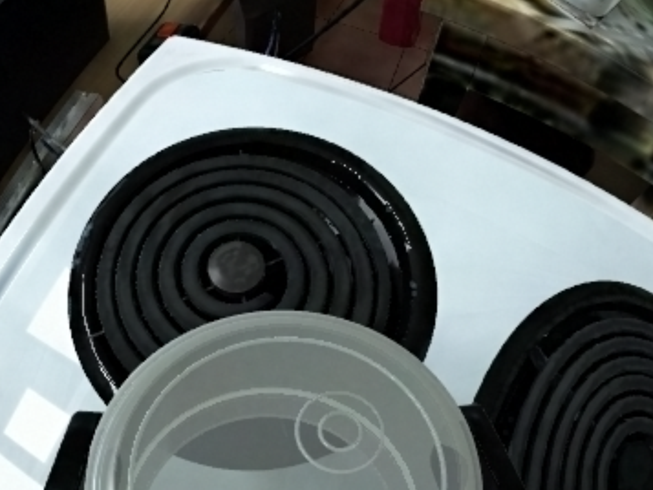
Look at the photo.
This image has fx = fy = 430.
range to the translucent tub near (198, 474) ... 6 centimetres.
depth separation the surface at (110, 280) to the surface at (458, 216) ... 5 centimetres.
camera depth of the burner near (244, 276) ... 20 centimetres.
